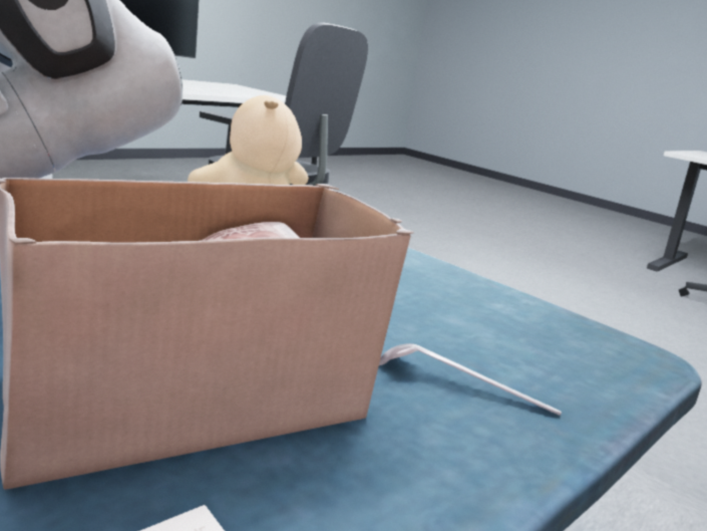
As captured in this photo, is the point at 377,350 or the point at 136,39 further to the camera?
the point at 136,39

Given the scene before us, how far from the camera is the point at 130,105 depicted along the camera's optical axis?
532 mm

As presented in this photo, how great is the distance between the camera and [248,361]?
0.399m

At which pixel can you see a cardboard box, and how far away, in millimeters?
(289, 320), 400 millimeters

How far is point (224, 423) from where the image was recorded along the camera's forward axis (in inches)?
16.13

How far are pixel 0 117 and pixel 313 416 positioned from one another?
32.7 cm

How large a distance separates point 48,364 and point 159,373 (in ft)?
0.192

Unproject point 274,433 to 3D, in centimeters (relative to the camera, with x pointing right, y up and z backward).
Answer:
(-5.3, -11.4, -43.3)

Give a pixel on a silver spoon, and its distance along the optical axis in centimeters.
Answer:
(388, 356), 53.4 centimeters

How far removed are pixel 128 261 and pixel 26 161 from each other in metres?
0.236

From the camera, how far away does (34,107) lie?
0.497 m

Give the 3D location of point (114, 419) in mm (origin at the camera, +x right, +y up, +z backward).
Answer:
(-137, -88, -372)

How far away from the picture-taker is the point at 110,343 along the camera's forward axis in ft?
1.151

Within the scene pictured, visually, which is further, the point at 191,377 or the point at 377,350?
the point at 377,350

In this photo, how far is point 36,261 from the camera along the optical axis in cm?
31.5

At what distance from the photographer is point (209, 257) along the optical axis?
0.355 m

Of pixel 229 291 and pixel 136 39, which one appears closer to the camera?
pixel 229 291

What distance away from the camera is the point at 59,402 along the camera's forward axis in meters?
0.352

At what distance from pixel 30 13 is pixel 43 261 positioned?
0.258 meters
